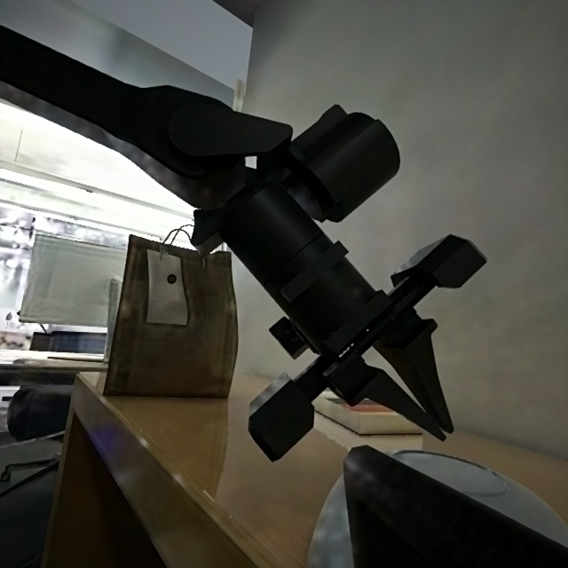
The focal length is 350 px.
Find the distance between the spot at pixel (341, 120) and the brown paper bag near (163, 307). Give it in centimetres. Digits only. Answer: 58.4
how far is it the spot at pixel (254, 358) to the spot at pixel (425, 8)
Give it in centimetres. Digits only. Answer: 115.6
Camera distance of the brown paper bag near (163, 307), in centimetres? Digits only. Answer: 72.8
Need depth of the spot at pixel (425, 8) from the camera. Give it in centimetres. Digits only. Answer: 91.1
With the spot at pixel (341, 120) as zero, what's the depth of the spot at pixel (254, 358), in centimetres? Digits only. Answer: 102.0
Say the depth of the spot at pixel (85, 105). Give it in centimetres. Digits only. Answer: 22.6
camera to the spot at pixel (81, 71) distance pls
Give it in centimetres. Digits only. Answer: 22.9
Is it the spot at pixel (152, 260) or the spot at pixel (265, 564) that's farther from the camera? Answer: spot at pixel (152, 260)
